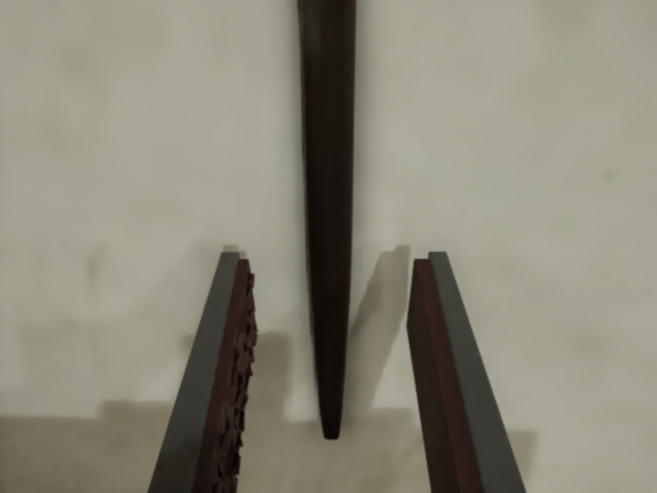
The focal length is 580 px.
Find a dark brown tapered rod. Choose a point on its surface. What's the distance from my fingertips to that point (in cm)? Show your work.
Where the fingertips would meet: at (333, 293), depth ≈ 12.0 cm
Dark brown tapered rod: at (323, 173), depth ≈ 12.1 cm
Forward = object depth − fingertip depth = 12.1 − 12.0 = 0.1 cm
Right of the fingertips ≈ -0.2 cm
Down from the fingertips ≈ -2.5 cm
Straight-line distance = √(forward² + right² + down²) = √(0.1² + (-0.2)² + (-2.5)²) = 2.5 cm
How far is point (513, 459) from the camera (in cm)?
7.8
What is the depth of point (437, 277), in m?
0.108
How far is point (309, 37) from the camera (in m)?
0.108
